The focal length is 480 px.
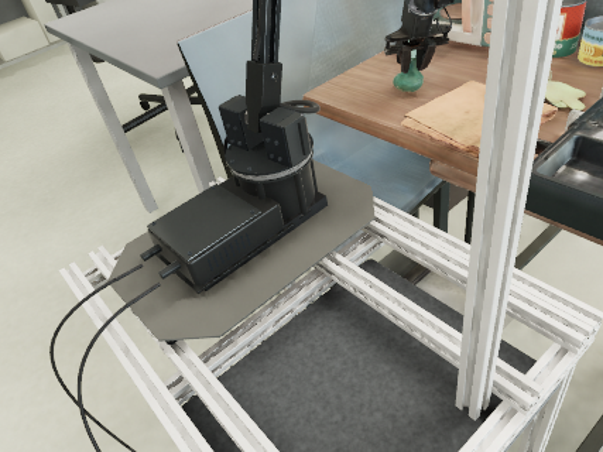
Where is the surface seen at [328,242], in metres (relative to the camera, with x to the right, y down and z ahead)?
(0.029, 0.018, 0.526)

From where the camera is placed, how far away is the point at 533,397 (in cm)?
37.5

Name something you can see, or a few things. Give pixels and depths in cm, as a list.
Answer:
- green broccoli (403, 84): 77.9 cm

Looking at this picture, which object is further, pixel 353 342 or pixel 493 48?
pixel 353 342

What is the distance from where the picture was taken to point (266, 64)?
0.472 meters

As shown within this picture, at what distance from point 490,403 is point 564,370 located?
0.066 metres

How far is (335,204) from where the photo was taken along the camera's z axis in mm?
576

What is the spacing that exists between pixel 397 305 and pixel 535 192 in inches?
8.05

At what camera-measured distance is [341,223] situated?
1.794ft

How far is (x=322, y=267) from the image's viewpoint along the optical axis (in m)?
0.533

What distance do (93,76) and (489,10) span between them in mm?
1198

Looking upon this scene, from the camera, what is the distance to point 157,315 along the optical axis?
1.572 ft

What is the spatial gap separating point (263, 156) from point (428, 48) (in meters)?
0.375

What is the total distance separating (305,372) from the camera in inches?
18.45

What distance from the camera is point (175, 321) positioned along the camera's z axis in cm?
47.0

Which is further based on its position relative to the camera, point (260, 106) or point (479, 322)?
point (260, 106)

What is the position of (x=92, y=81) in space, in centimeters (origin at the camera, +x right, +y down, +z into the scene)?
(-66.2, -45.8, 151.8)

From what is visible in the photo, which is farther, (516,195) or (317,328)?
(317,328)
